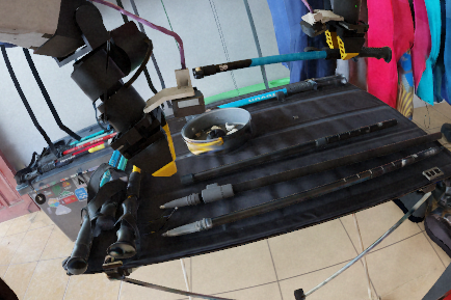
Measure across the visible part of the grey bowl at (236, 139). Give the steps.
Real size ≈ 14.1 cm
Edges: (183, 140), (250, 124)
Size in pixels = √((250 − 183)² + (140 − 124)²) = 69 px
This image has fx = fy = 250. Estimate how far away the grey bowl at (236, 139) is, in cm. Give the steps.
Depth = focal length × real size ÷ size in pixels = 250 × 14.1 ÷ 69 = 51.1 cm
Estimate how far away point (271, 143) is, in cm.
48.4
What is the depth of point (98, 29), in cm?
24.5
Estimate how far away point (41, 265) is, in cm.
118.1
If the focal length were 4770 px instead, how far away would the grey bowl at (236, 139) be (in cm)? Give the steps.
Depth = focal length × real size ÷ size in pixels = 4770 × 14.1 ÷ 69 = 974.7 cm
